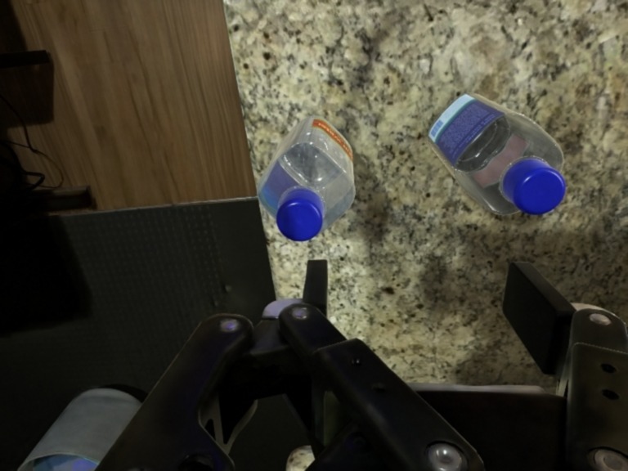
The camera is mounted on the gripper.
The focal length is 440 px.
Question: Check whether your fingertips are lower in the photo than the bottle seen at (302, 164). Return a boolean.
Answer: True.

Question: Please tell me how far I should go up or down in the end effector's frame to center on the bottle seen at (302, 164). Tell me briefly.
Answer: 0.5 inches up in the tool frame.

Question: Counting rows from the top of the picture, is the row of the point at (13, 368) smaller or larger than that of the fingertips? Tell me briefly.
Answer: The row number is larger for the point at (13, 368).

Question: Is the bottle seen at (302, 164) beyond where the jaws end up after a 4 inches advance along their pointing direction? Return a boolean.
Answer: True

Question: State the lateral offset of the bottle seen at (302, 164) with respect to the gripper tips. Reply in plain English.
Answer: 2.0 inches left to line up with the bottle seen at (302, 164).

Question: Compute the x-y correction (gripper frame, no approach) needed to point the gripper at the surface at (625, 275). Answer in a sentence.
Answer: The alignment correction needed for the surface at (625, 275) in the end effector's frame is 11.4 inches right and 5.3 inches down.

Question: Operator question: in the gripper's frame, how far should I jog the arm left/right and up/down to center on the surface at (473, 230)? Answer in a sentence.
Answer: The sideways and vertical offset from the gripper's axis to the surface at (473, 230) is 4.7 inches right and 3.4 inches down.

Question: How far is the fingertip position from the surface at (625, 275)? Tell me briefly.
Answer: 17.0 inches away.

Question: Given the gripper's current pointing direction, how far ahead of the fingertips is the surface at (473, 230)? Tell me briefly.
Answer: Close to 11.4 inches.

